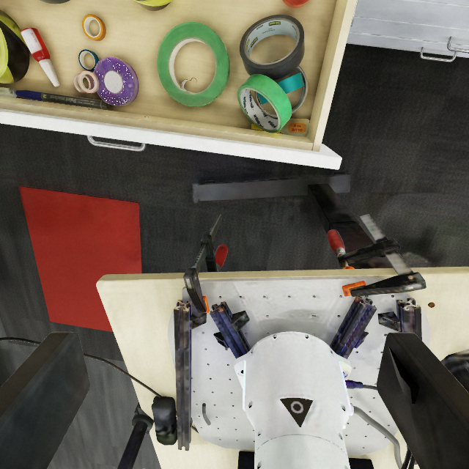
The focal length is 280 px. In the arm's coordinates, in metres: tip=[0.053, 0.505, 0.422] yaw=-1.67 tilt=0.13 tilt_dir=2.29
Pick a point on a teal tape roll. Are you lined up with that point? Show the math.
Teal tape roll: at (289, 86)
Going straight down, the gripper lands at: (255, 152)
Offset right in the picture ≈ 0.047 m
Offset up in the picture ≈ 0.091 m
Picture right, in the arm's axes = (cos(yaw), sin(yaw)) = (cos(-1.67), sin(-1.67)) = (-0.099, -0.995)
Picture up, in the arm's axes = (-sin(yaw), cos(yaw)) = (0.995, -0.099)
Move = offset right × picture right + offset up × picture up = 0.047 × (-0.099, -0.995) + 0.091 × (0.995, -0.099) = (0.086, -0.056) m
New position = tip + move = (0.053, 0.505) + (0.086, -0.056) = (0.139, 0.449) m
Distance to move = √(0.086² + (-0.056)²) = 0.103 m
Lined up (within 0.02 m)? 0.103 ≥ 0.02, so no
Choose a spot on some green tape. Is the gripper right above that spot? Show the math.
Green tape: at (259, 81)
Going straight down, the gripper lands at: (255, 152)
Offset right in the picture ≈ 0.003 m
Offset up in the picture ≈ 0.096 m
Picture right, in the arm's axes = (cos(yaw), sin(yaw)) = (cos(-1.67), sin(-1.67)) = (-0.099, -0.995)
Picture up, in the arm's axes = (-sin(yaw), cos(yaw)) = (0.995, -0.099)
Move = offset right × picture right + offset up × picture up = 0.003 × (-0.099, -0.995) + 0.096 × (0.995, -0.099) = (0.095, -0.012) m
New position = tip + move = (0.053, 0.505) + (0.095, -0.012) = (0.148, 0.493) m
Distance to move = √(0.095² + (-0.012)²) = 0.096 m
Lined up (within 0.02 m)? 0.096 ≥ 0.02, so no
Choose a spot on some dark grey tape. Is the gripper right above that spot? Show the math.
Dark grey tape: at (293, 60)
Going straight down, the gripper lands at: (255, 152)
Offset right in the picture ≈ 0.049 m
Offset up in the picture ≈ 0.123 m
Picture right, in the arm's axes = (cos(yaw), sin(yaw)) = (cos(-1.67), sin(-1.67)) = (-0.099, -0.995)
Picture up, in the arm's axes = (-sin(yaw), cos(yaw)) = (0.995, -0.099)
Move = offset right × picture right + offset up × picture up = 0.049 × (-0.099, -0.995) + 0.123 × (0.995, -0.099) = (0.118, -0.061) m
New position = tip + move = (0.053, 0.505) + (0.118, -0.061) = (0.171, 0.444) m
Distance to move = √(0.118² + (-0.061)²) = 0.133 m
Lined up (within 0.02 m)? 0.133 ≥ 0.02, so no
